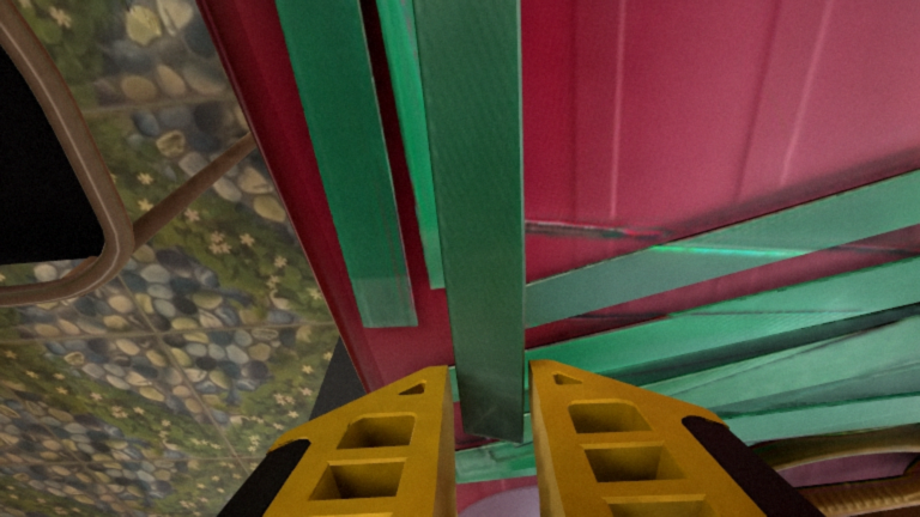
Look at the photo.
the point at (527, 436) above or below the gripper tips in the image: Below
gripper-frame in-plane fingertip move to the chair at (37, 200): Left 31.9 cm, down 6.3 cm
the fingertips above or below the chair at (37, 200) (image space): Below
